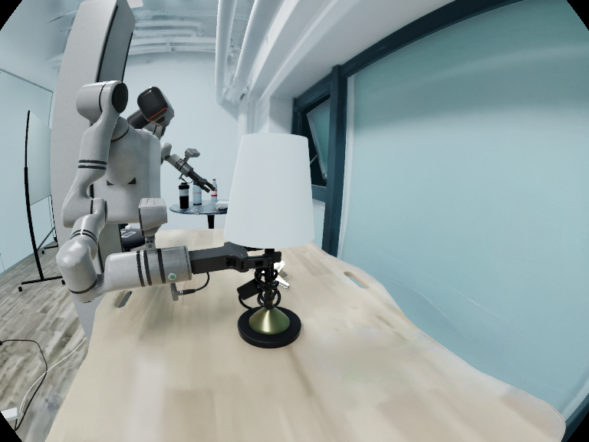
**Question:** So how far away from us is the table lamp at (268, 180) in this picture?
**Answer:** 13.4 inches

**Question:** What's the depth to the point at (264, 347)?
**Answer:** 16.0 inches

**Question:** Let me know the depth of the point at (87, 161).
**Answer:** 13.9 inches

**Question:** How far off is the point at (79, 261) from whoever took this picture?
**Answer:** 9.1 inches

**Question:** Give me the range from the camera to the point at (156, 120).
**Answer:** 22.2 inches

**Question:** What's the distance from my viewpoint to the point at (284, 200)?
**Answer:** 13.6 inches

